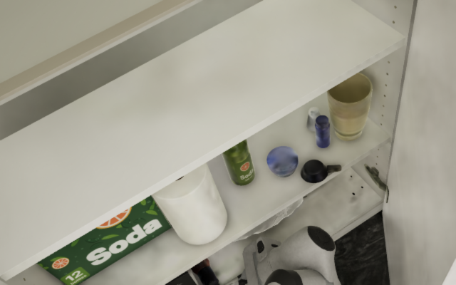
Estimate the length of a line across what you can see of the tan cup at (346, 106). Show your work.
True size ≈ 8.3 cm
Edges: (328, 106), (369, 106)
Size in the image = 369 − 328 = 41 px
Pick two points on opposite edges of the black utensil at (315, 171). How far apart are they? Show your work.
True size ≈ 8.3 cm
Edges: (300, 171), (338, 171)
Size in the image = 338 − 300 = 38 px
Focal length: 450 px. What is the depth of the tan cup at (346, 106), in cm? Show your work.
Depth = focal length × true size ÷ size in the image = 450 × 8.3 ÷ 41 = 91.1 cm
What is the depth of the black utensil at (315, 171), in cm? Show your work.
Depth = focal length × true size ÷ size in the image = 450 × 8.3 ÷ 38 = 98.3 cm
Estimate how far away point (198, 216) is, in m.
0.852
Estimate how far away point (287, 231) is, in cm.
122.3
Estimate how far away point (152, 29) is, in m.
0.836
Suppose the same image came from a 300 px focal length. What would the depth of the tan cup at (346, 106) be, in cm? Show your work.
Depth = focal length × true size ÷ size in the image = 300 × 8.3 ÷ 41 = 60.7 cm
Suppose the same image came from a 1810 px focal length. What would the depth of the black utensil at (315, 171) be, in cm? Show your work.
Depth = focal length × true size ÷ size in the image = 1810 × 8.3 ÷ 38 = 395.3 cm
